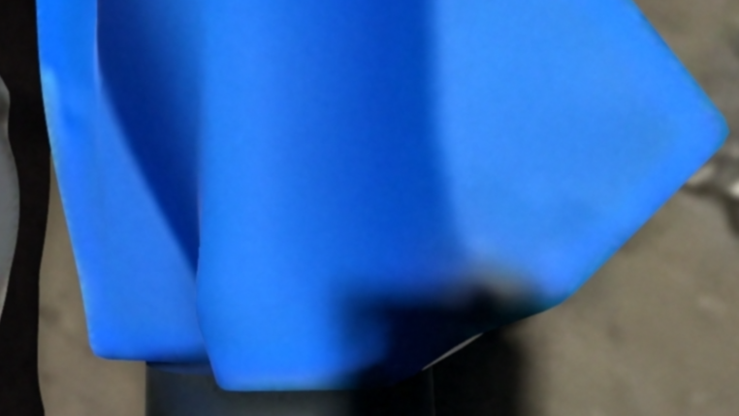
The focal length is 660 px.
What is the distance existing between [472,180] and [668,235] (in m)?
0.064

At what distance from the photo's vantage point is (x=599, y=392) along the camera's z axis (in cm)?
12.2

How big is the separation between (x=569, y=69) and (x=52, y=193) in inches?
3.65

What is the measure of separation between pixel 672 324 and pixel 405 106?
0.078m

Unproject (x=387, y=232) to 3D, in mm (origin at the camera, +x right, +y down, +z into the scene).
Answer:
(2, 3, 75)

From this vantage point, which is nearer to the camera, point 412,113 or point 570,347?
point 412,113

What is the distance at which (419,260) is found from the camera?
7.7cm

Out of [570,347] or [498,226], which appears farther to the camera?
[570,347]

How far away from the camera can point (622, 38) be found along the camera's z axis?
0.251 ft

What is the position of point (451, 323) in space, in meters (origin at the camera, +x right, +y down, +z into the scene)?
(0.010, 0.014, 0.080)

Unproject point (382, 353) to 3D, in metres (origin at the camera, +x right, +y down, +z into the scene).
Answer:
(0.001, 0.017, 0.077)

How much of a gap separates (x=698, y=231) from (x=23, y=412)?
12.5 cm

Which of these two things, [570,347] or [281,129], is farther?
[570,347]

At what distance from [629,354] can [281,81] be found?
87 mm

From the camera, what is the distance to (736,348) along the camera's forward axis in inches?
4.85

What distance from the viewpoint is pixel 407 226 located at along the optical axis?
0.075 meters

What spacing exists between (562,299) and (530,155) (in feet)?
0.060

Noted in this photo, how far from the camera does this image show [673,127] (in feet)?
0.256

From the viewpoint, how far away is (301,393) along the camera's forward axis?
78 mm

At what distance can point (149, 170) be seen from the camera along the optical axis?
0.266 feet

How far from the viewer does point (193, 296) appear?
0.287 ft
